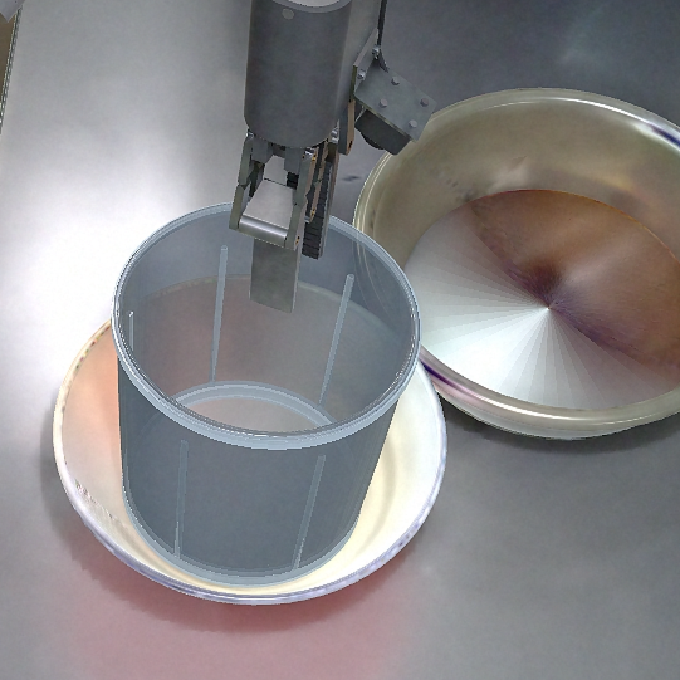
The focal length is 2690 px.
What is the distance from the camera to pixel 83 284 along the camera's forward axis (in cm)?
154.9

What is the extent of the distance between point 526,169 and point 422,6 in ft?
0.57

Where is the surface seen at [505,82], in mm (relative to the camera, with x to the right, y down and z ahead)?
(103, -159, 1666)

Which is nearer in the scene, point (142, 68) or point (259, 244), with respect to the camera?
point (259, 244)

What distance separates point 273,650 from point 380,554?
0.10 m

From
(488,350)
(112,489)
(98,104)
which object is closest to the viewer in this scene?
(112,489)

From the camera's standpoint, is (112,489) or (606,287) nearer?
(112,489)

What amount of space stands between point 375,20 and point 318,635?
1.282 ft

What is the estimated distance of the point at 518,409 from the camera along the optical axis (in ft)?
4.65

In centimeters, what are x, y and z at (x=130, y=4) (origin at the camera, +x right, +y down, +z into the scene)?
(-13.1, -20.9, 167.7)

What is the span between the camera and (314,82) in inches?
44.58

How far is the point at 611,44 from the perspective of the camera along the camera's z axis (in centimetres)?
169.2

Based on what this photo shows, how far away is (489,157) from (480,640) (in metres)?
0.30

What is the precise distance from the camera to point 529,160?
157.3 cm

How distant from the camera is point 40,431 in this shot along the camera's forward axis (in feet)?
4.88

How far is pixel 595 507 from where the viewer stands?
1.49 meters

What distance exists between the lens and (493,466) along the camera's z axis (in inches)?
59.06

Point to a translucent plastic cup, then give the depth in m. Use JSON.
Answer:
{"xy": [238, 415], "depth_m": 1.458}
